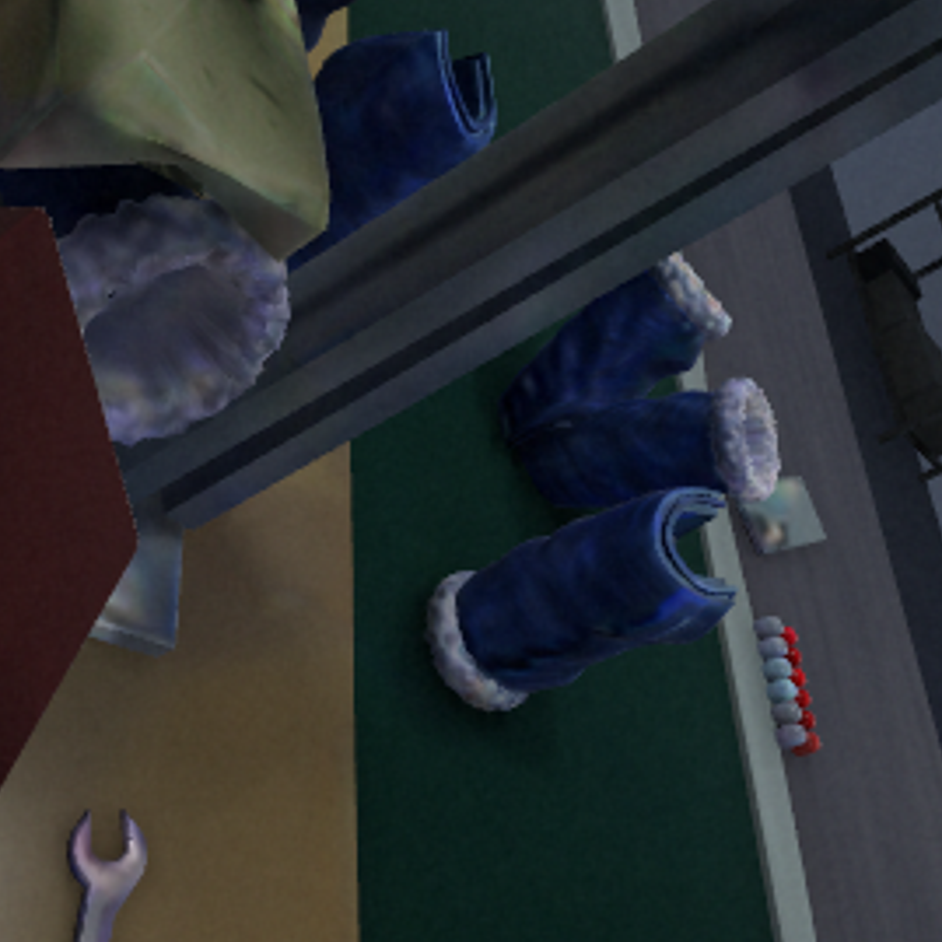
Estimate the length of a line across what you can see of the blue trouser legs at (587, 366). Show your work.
Actual size: about 14.4 cm
Opposite edges: (500, 421), (706, 294)
Size in the image = sqrt((706 - 500)^2 + (421 - 294)^2) = 242 px
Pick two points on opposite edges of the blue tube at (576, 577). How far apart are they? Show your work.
Actual size: about 6.6 cm
Opposite edges: (558, 529), (606, 658)
Size in the image = sqrt((606 - 558)^2 + (658 - 529)^2) = 138 px
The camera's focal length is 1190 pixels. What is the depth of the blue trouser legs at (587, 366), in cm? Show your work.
Depth = focal length * actual size / size in the image = 1190 * 14.4 / 242 = 70.8 cm
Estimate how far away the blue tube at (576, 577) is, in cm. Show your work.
Depth = focal length * actual size / size in the image = 1190 * 6.6 / 138 = 56.9 cm
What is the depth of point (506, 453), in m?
0.72
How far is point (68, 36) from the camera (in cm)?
24.2
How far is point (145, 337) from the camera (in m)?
0.33
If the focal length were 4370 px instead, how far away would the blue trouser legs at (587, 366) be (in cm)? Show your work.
Depth = focal length * actual size / size in the image = 4370 * 14.4 / 242 = 260.0 cm
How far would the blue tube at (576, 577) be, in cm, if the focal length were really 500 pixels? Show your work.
Depth = focal length * actual size / size in the image = 500 * 6.6 / 138 = 23.9 cm
